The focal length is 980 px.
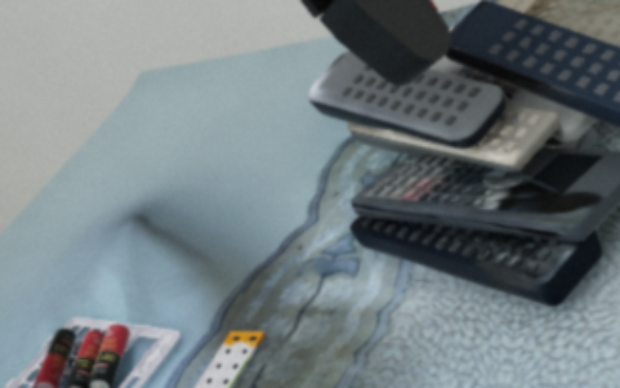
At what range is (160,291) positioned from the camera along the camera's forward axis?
0.668 meters

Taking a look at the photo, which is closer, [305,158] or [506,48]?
[506,48]

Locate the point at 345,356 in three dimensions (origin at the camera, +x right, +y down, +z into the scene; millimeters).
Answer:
(18, 87, 522)

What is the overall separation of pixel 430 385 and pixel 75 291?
0.336 meters

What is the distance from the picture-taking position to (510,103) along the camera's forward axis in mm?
561

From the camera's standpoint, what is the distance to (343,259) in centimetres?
59.4

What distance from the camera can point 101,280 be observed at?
0.719m

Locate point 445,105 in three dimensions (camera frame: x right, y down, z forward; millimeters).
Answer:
(76, -49, 548)

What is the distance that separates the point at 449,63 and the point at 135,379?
26.8 centimetres

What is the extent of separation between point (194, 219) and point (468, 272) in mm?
275

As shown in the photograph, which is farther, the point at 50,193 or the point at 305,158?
the point at 50,193

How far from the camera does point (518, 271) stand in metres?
0.471

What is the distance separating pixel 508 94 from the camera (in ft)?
1.849

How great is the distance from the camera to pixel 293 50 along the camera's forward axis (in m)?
0.878

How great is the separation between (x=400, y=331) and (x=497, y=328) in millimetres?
58

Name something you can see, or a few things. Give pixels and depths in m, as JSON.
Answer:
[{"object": "white perforated strip", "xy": [221, 379], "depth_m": 0.554}, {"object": "navy remote", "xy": [601, 92], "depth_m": 0.512}, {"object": "dark grey scientific calculator", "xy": [535, 204], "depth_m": 0.490}, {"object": "black remote", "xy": [516, 263], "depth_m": 0.474}]

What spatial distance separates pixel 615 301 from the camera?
45.4 cm
